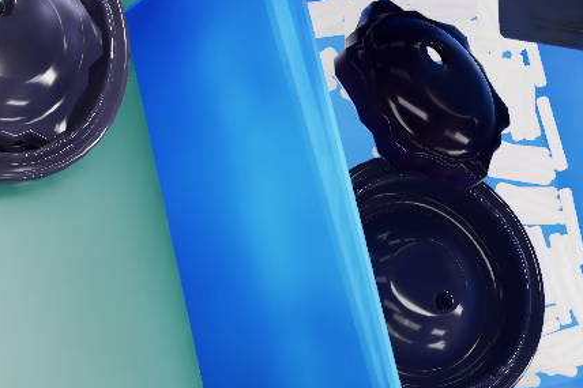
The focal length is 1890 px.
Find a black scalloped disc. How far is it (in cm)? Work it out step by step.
Position in the image: (440, 100)
Endpoints: (369, 4), (475, 186)
Size in pixels = sqrt((475 - 369)^2 + (186 - 4)^2) = 211 px
True size: about 4.9 cm
Distance = focal length * true size / size in pixels = 1890 * 4.9 / 211 = 43.9 cm
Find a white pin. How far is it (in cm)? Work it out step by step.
Position in the image: (571, 226)
Endpoints: (564, 187), (580, 263)
Size in pixels = sqrt((580 - 564)^2 + (263 - 187)^2) = 78 px
True size: about 1.9 cm
Distance = focal length * true size / size in pixels = 1890 * 1.9 / 78 = 46.0 cm
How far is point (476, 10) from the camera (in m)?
0.47
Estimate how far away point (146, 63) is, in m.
0.41
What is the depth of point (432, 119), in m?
0.43
